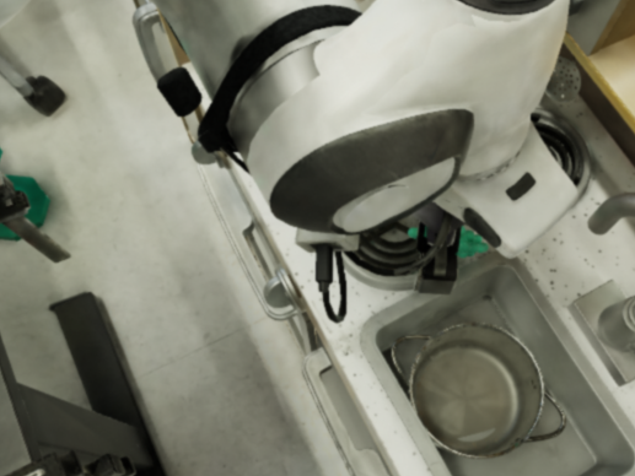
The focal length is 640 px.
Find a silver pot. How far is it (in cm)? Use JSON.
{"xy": [496, 379], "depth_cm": 67.5}
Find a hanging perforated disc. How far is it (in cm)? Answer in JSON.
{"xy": [572, 72], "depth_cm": 63.6}
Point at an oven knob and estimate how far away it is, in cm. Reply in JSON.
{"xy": [279, 290], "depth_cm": 66.9}
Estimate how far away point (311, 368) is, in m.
0.730
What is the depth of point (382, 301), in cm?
62.9
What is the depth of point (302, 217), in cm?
31.5
